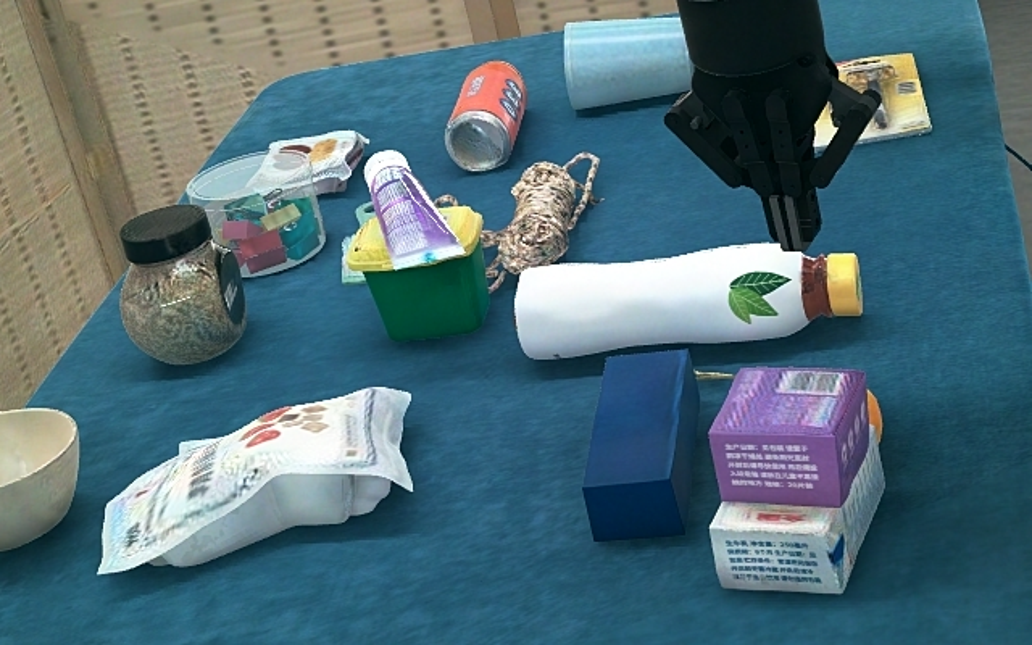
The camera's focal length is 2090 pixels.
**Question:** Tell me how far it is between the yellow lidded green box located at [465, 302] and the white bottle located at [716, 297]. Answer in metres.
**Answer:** 0.2 m

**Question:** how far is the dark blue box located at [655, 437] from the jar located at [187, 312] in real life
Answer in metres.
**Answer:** 0.4 m

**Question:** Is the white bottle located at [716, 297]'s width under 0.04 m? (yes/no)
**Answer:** no

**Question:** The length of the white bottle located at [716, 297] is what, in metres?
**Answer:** 0.2 m

